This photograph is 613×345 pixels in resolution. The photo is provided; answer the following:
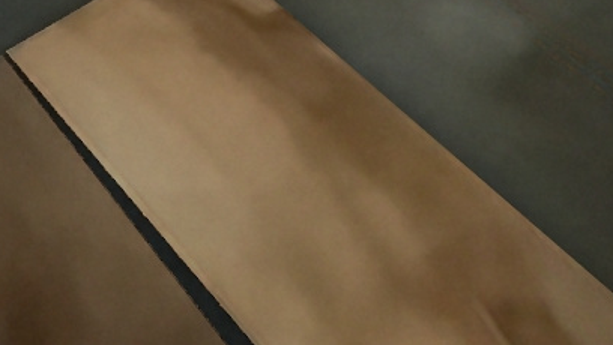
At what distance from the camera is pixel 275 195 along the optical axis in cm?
17.4

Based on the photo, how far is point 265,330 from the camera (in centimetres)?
15.8

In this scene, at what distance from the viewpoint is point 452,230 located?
16.7 centimetres

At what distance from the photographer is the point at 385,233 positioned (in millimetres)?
167

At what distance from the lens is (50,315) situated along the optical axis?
16.3cm

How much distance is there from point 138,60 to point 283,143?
59 millimetres

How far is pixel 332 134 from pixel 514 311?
0.073m

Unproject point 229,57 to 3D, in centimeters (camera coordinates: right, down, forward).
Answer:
(-2.6, -3.9, 19.6)

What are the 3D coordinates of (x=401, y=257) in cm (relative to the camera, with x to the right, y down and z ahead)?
(2.7, 2.4, 16.4)

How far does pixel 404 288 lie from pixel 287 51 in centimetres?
8.7

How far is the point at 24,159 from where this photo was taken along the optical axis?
0.183 metres

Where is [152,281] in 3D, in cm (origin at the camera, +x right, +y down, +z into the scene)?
(-4.3, 3.0, 16.5)

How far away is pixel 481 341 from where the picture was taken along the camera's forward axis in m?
0.154

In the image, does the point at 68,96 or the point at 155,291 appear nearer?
the point at 155,291

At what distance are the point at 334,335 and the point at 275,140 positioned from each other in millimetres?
62

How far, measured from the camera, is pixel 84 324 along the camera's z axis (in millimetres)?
161

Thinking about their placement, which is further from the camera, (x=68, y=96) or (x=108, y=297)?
(x=68, y=96)

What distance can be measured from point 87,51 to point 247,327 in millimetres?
109

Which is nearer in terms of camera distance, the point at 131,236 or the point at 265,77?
the point at 131,236

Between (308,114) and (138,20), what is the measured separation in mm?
71

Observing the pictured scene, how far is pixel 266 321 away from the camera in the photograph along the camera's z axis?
0.521 ft
